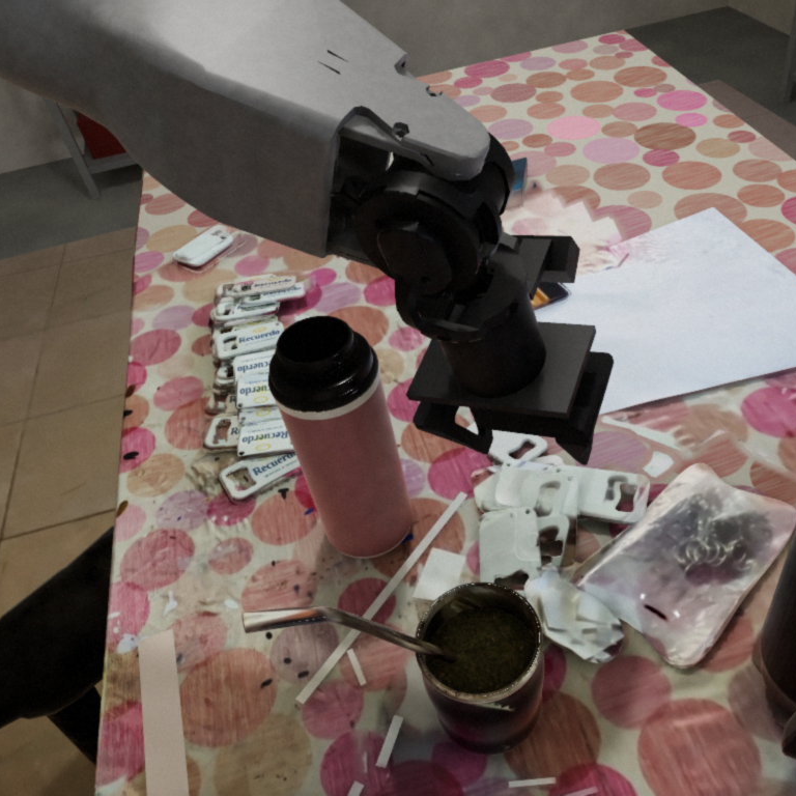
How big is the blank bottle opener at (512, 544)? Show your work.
True size ≈ 5.0 cm
Edge pixels: (479, 546), (539, 543)
Apparent size = sqrt((539 - 479)^2 + (546 - 543)^2) = 60 px
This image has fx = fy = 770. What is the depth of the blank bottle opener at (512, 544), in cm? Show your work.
Distance = focal length * true size / apparent size = 770 * 5.0 / 60 = 64.2 cm
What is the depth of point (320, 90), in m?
0.324
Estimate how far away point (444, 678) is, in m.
0.473
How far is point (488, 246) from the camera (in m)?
0.361
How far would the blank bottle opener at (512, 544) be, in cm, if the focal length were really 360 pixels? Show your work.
Distance = focal length * true size / apparent size = 360 * 5.0 / 60 = 30.0 cm
